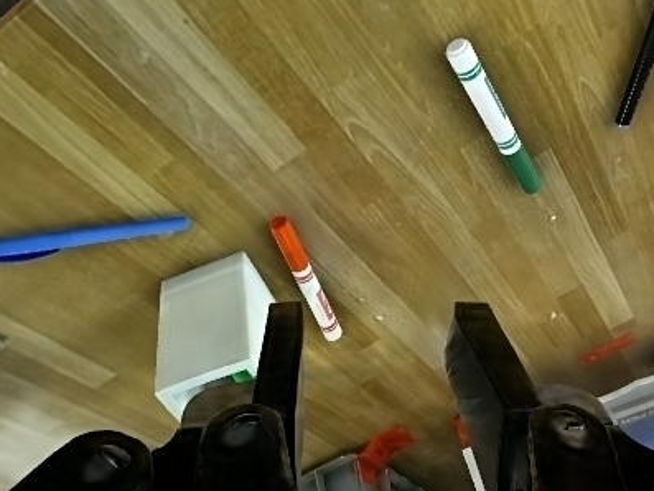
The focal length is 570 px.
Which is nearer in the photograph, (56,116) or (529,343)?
(56,116)

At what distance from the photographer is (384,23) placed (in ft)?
1.049

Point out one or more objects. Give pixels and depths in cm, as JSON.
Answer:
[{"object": "blue marker", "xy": [132, 228], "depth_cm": 37.8}, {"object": "black marker", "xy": [631, 98], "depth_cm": 37.3}]

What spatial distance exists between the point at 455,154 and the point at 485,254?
11.1 cm

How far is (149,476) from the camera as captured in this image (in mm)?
79

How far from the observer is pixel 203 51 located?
0.313m

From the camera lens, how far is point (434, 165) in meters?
0.396

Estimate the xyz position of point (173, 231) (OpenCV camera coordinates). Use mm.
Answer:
(-106, -10, 397)

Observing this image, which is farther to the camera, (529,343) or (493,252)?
(529,343)

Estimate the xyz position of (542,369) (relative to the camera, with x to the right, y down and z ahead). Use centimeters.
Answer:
(22.5, 12.8, 60.4)

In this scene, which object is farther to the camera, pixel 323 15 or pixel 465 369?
pixel 323 15

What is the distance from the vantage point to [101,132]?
33.6 centimetres

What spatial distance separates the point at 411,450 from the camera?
0.673 meters

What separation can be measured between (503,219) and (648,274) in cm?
18.1

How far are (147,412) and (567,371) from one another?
1.400ft

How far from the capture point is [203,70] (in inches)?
12.62

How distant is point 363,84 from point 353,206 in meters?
0.096

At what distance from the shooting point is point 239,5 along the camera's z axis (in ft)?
0.982
